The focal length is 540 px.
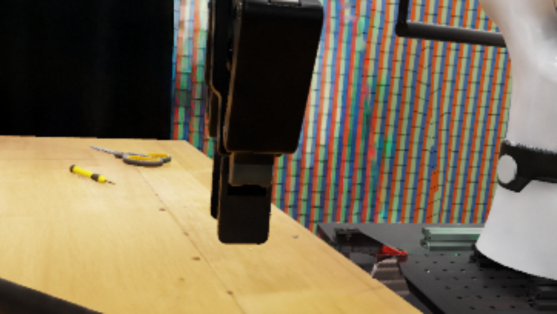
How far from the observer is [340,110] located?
1.521 metres

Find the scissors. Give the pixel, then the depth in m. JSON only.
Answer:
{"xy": [145, 162], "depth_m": 0.866}

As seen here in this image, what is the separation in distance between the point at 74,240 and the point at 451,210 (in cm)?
134.9

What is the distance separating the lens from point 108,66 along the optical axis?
1.275 meters

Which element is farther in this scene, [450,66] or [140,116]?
[450,66]

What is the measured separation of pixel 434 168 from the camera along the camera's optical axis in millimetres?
1628

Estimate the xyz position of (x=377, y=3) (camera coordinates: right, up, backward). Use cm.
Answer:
(27.1, 42.0, -147.7)

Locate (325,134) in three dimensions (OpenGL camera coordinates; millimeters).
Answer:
(131, 64, -1529)

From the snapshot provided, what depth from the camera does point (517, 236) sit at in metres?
0.636

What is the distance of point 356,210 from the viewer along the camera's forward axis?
63.35 inches

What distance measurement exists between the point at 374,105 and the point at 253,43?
139.9 centimetres

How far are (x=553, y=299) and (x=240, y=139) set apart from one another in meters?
0.560

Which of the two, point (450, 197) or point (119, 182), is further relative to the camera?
point (450, 197)

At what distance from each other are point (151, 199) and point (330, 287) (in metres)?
0.308

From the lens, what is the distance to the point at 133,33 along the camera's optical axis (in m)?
1.262

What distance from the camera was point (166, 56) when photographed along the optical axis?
4.244ft

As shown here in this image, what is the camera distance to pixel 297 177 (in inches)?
60.76

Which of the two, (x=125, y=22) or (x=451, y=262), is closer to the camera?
(x=451, y=262)
